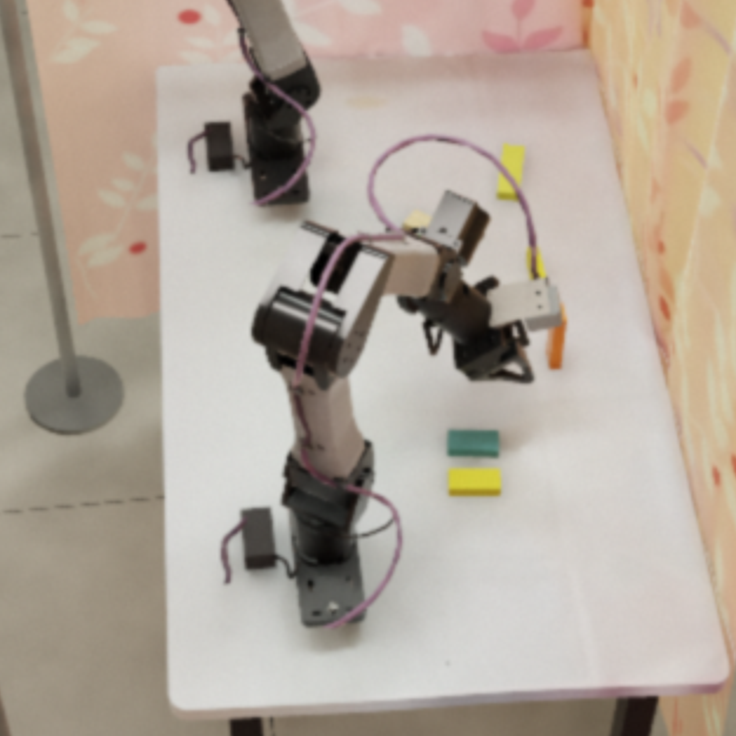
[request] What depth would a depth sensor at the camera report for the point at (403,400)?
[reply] It's roughly 2.33 meters from the lens.
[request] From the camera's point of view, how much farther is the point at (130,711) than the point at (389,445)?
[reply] By about 0.63 meters.
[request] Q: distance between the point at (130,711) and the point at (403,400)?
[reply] Around 0.84 meters, point to point.
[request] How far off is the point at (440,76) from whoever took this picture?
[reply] Roughly 2.69 meters from the viewpoint.
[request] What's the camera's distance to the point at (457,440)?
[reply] Estimated at 2.27 meters.
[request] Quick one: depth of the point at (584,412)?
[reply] Roughly 2.32 meters.
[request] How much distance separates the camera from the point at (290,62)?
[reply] Maybe 2.40 meters.
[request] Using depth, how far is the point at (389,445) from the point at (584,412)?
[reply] Somewhere around 0.24 meters.
